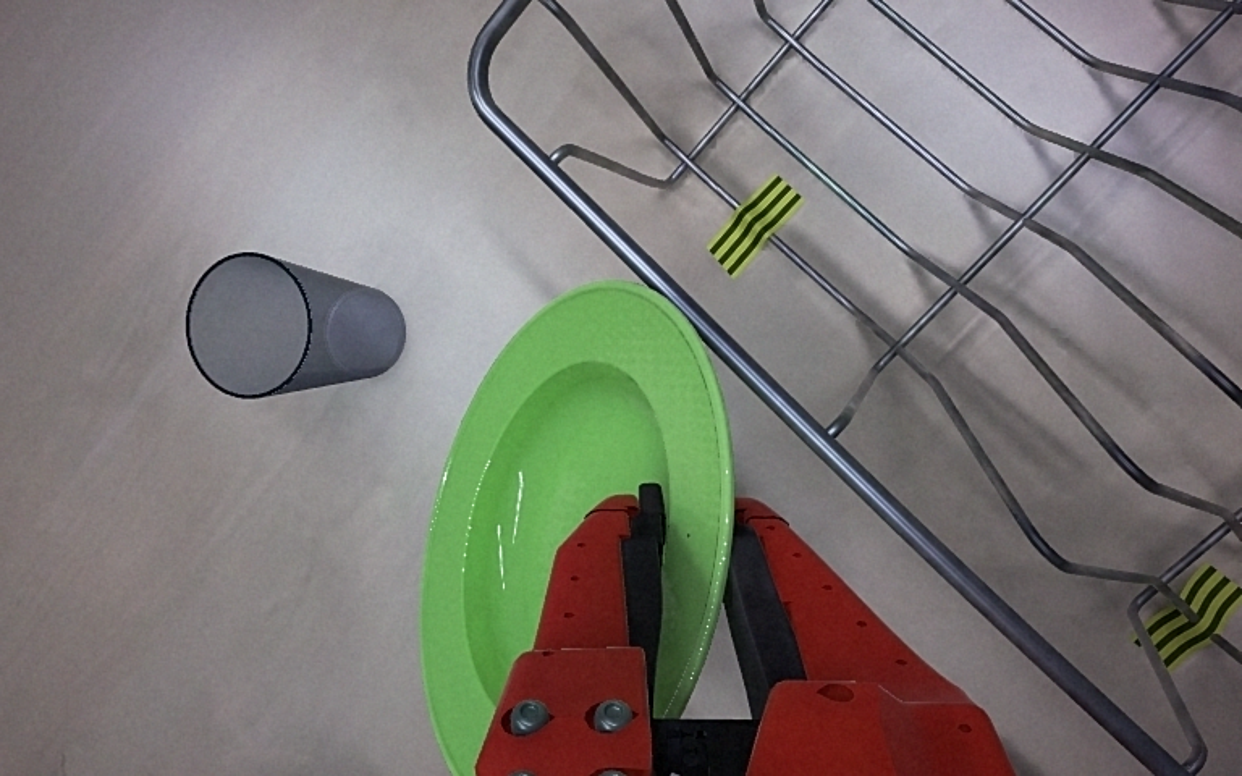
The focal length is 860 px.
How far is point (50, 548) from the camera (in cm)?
37.6
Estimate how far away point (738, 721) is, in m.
0.113
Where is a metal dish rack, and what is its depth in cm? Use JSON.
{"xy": [1019, 636], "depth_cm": 18.0}
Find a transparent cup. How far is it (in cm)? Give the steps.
Position in the image: (346, 325)
Edges: (187, 306), (389, 368)
Apparent span = √((389 - 187)² + (368 - 306)²) = 211 px
True span ≈ 7.1 cm
Depth = focal length · true span / apparent span = 860 · 7.1 / 211 = 28.9 cm
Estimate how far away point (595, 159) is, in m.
0.229
